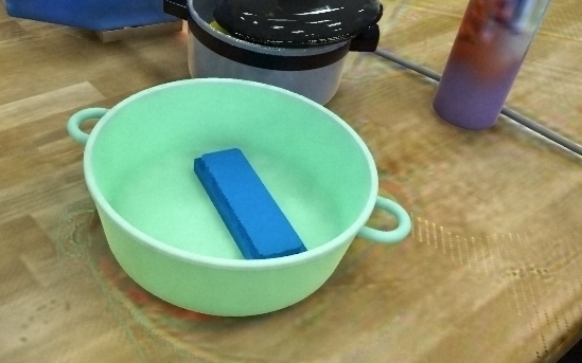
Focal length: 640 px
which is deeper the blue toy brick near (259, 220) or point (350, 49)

point (350, 49)

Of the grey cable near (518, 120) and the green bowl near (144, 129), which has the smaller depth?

green bowl

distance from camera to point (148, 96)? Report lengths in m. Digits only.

0.372

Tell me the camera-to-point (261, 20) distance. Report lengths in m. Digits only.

0.419

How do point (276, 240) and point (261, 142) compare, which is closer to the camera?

point (276, 240)

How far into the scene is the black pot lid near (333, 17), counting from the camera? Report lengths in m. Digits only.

0.419

